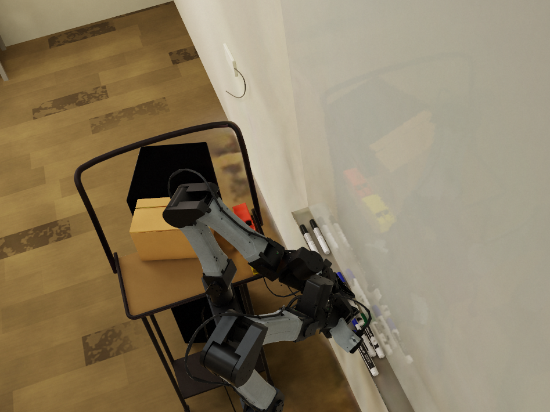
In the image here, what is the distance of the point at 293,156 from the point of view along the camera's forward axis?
221.3 cm

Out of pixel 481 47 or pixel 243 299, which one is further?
pixel 243 299

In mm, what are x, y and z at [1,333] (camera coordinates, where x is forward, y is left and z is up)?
(2952, 1197, -558)

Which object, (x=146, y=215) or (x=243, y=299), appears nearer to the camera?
(x=146, y=215)

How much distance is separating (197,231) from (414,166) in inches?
28.45

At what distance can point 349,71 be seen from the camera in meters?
1.265

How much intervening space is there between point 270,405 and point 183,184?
56.4 centimetres

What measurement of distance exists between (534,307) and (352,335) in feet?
2.622

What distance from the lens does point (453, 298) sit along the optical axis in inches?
43.19

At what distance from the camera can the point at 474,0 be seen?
74.7 centimetres

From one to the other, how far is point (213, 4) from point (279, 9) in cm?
126.2

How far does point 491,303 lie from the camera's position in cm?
95.1

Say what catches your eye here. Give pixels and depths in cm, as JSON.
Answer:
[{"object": "trolley", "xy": [162, 287], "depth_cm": 206.7}]

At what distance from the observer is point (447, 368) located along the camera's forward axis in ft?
4.074

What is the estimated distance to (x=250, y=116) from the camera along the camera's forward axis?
2.895 meters

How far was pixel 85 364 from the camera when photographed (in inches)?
109.35

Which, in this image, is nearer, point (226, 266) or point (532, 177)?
point (532, 177)

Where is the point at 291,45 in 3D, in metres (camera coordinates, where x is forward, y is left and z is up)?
(1.665, -0.040, 0.391)
